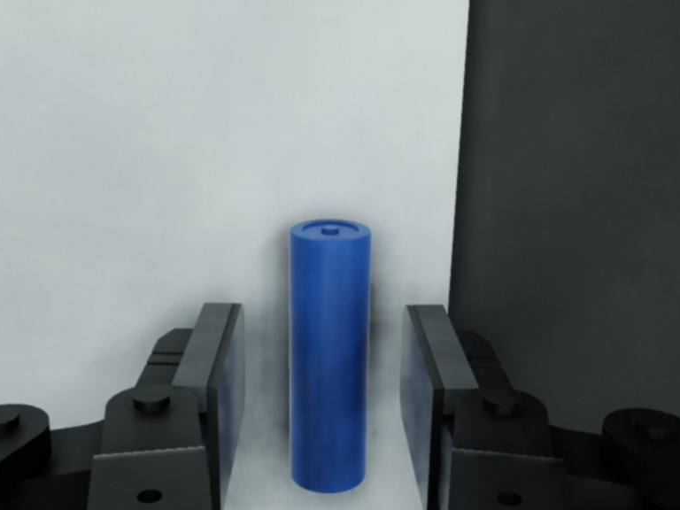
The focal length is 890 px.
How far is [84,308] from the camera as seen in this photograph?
0.170 m

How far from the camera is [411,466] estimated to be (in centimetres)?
18.2

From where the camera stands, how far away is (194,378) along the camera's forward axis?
5.05 inches

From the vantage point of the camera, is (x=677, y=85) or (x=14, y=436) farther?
(x=677, y=85)

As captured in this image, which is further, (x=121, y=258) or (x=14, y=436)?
(x=121, y=258)

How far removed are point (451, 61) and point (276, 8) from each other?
0.032m

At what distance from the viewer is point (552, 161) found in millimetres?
171

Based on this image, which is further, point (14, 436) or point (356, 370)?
point (356, 370)

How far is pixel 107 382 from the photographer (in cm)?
17.5

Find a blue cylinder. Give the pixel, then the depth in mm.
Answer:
(319,382), 160 mm

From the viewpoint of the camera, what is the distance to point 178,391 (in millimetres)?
122

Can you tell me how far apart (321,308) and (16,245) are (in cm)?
5.9

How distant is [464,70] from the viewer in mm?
159

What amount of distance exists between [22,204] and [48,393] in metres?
0.039

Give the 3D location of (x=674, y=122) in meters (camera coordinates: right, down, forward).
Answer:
(0.063, -0.025, 0.170)

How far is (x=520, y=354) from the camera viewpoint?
0.600 ft

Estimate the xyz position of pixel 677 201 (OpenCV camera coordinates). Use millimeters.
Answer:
(65, -10, 174)
